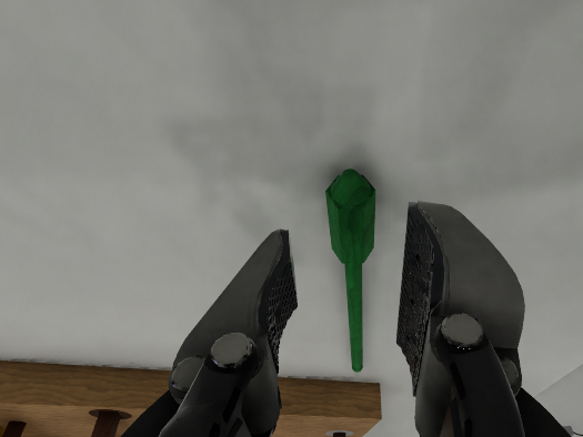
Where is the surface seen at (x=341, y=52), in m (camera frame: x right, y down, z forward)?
(0.015, -0.047, 0.116)

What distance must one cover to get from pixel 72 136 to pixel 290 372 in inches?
9.24

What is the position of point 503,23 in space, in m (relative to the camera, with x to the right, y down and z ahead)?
(0.058, -0.053, 0.103)

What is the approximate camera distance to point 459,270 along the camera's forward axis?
0.081 m

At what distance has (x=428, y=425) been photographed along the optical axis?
0.095 m

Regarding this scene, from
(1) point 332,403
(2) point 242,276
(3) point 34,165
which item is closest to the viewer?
(2) point 242,276

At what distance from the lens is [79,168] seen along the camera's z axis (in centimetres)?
16.5

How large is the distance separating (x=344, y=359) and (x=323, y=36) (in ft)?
0.792

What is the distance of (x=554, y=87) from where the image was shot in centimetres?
11.4

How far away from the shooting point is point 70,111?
0.145 m

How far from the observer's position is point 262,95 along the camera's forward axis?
13.1cm

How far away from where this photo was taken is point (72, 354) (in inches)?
12.31

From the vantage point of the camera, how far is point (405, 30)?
0.356 ft

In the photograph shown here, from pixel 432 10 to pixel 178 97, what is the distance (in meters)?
0.079

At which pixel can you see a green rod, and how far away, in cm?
(348, 242), 15.8 cm

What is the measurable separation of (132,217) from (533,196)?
0.541ft

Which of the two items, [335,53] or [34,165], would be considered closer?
[335,53]
